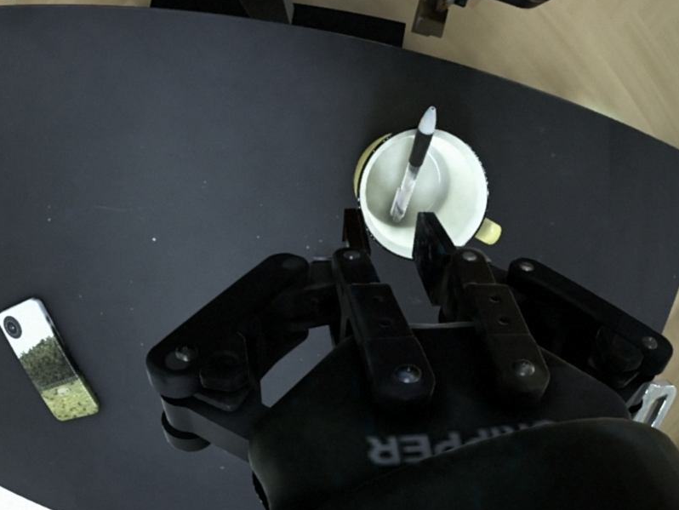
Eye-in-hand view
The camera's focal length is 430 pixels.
Find the distance between the point at [57, 168] and the camera. Use cm. Number only.
=> 34.7
From the camera's point of view, which is nearer: the point at [307, 327] or the point at [350, 222]?
=> point at [307, 327]
What's the distance to the point at [97, 18] from the camera position? Use cm. Number only.
=> 31.0
How far away from the viewer does the point at [372, 47] sit? Use cm. Number only.
=> 33.5
What distance separates the point at [540, 103] from the camera? Use cm. Number only.
=> 35.4
distance from camera to the point at [293, 175]? Use cm. Number only.
=> 36.3
How far is the point at [57, 168] from the point at [97, 18]? Use cm. Number only.
=> 14.9
